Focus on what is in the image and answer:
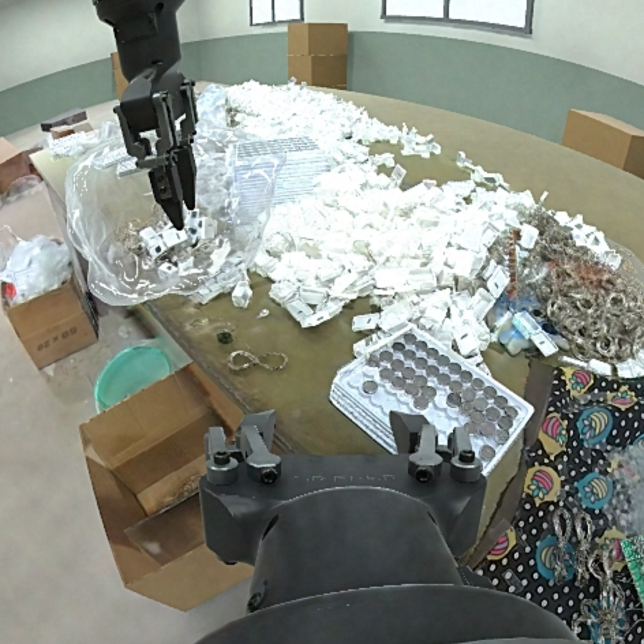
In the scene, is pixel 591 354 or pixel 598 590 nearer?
pixel 598 590

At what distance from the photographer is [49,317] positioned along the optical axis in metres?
1.192

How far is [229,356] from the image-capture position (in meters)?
0.337

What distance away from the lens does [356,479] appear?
11.9 cm

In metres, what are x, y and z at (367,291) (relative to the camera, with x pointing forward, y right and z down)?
(0.398, 0.046, -0.031)

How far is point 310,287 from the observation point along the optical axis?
39.3 centimetres

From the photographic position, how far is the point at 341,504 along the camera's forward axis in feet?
0.266

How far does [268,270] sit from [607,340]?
37.2 centimetres

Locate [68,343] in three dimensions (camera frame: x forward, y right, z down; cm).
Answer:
(128.0, -94.6, 8.2)

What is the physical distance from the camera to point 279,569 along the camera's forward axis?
6.5cm

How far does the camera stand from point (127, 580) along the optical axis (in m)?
0.510

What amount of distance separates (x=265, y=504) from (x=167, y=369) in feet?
3.764

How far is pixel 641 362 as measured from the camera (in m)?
0.319

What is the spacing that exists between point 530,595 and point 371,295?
30.6cm

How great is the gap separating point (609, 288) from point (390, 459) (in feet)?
1.159

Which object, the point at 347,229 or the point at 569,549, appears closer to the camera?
the point at 569,549

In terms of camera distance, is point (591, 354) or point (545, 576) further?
point (591, 354)
